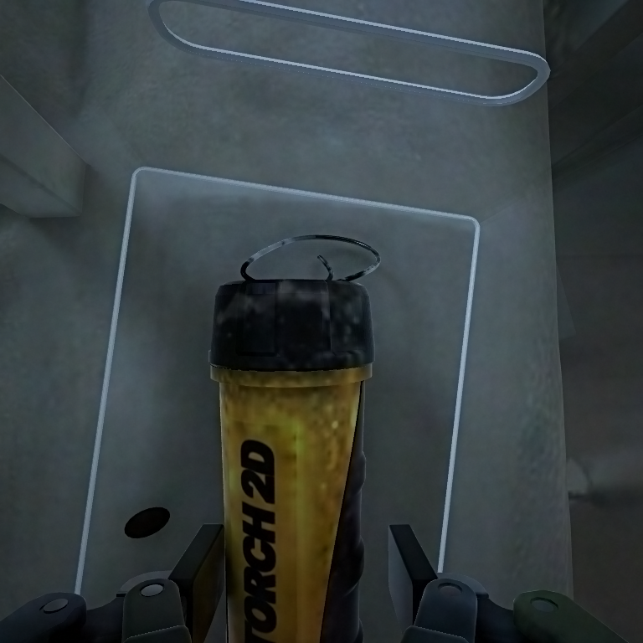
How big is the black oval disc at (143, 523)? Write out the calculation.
True size ≈ 1.7 cm
Edges: (125, 533), (168, 511)
Apparent size = √((168 − 125)² + (533 − 511)²) = 48 px
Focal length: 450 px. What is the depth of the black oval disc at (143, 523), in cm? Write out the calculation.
Distance from the camera = focal length × true size ÷ apparent size = 450 × 1.7 ÷ 48 = 15.9 cm
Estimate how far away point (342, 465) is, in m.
0.128
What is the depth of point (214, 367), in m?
0.130
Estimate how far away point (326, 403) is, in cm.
12.4
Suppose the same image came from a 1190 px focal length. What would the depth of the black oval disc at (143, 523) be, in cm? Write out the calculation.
Distance from the camera = focal length × true size ÷ apparent size = 1190 × 1.7 ÷ 48 = 42.1 cm
